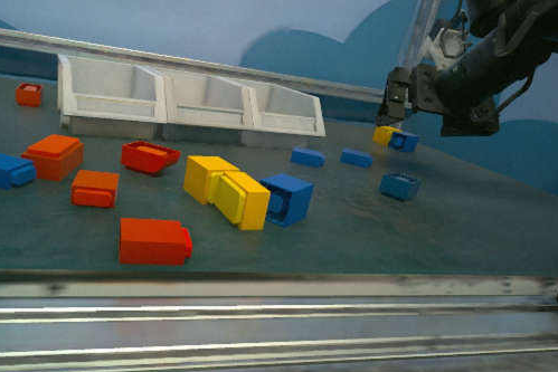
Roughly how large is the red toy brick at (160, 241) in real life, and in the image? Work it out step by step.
True span: about 4.5 cm
Edges: (118, 240), (192, 242)
Apparent span = sqrt((192 - 118)^2 + (242 - 240)^2) = 74 px
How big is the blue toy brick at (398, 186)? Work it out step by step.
True span: about 4.3 cm
Edges: (381, 181), (417, 193)
Apparent span = sqrt((417 - 381)^2 + (193 - 181)^2) = 38 px
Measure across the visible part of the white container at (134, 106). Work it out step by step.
True span: about 12.8 cm
Edges: (58, 93), (165, 101)
Apparent span = sqrt((165 - 58)^2 + (101 - 93)^2) = 107 px
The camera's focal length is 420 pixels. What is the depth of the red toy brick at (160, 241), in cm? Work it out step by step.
Depth = focal length * true span / apparent span = 420 * 4.5 / 74 = 25.5 cm
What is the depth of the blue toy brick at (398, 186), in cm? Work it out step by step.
Depth = focal length * true span / apparent span = 420 * 4.3 / 38 = 47.5 cm
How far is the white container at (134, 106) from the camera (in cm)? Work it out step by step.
Depth = focal length * true span / apparent span = 420 * 12.8 / 107 = 50.2 cm
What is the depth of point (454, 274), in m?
0.31
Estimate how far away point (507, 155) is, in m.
0.78
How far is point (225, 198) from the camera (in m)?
0.34
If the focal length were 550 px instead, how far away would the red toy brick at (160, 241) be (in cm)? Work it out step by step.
Depth = focal length * true span / apparent span = 550 * 4.5 / 74 = 33.4 cm
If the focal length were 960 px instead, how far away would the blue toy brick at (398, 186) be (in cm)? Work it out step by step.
Depth = focal length * true span / apparent span = 960 * 4.3 / 38 = 108.6 cm
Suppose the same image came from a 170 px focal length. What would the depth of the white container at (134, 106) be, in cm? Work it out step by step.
Depth = focal length * true span / apparent span = 170 * 12.8 / 107 = 20.3 cm
